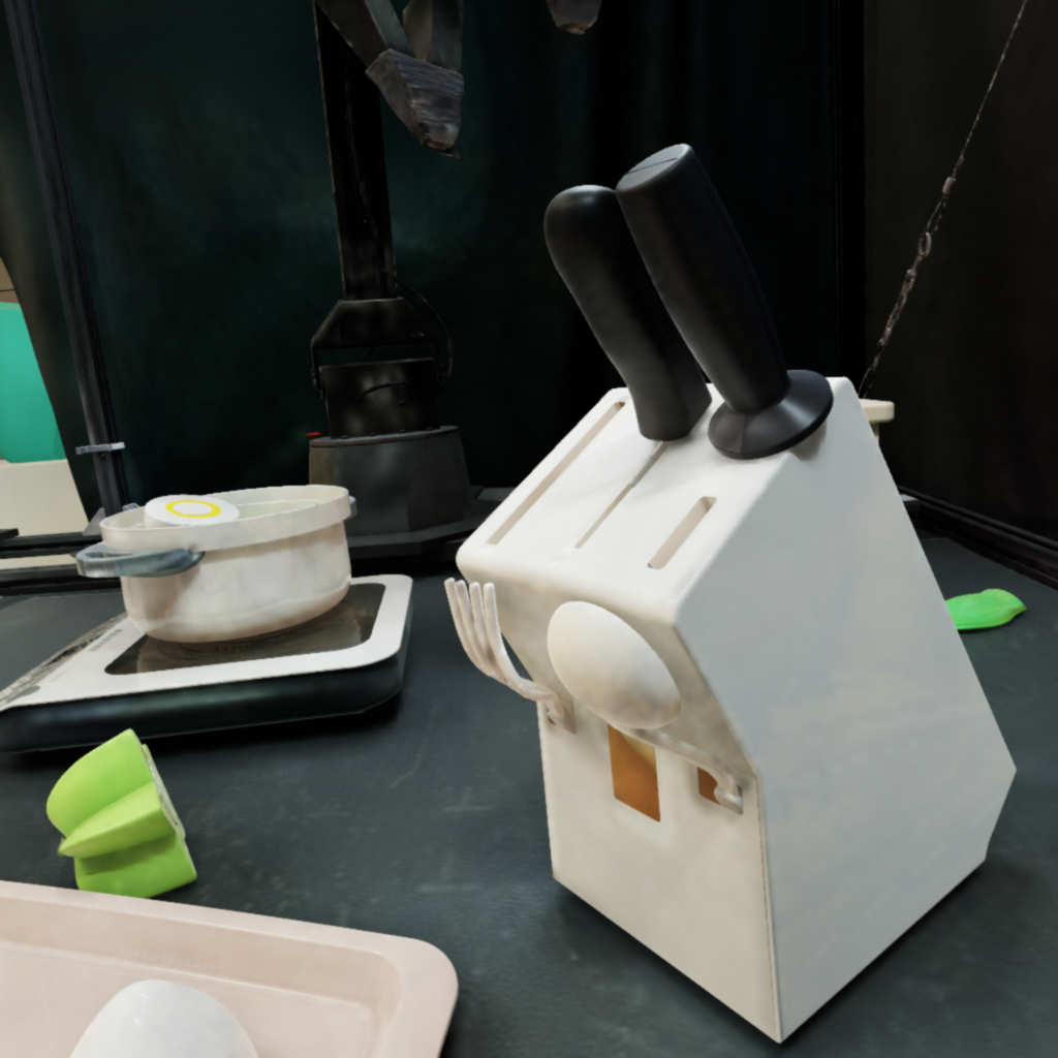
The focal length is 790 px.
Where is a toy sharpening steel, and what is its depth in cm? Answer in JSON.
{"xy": [706, 314], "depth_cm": 13.5}
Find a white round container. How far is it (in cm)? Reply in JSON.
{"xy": [281, 569], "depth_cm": 35.8}
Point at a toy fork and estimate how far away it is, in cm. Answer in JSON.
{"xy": [480, 626], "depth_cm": 17.8}
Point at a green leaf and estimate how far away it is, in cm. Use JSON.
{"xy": [1001, 607], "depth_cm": 39.9}
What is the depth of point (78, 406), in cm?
83.1
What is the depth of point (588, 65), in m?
0.73
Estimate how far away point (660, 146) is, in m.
0.73
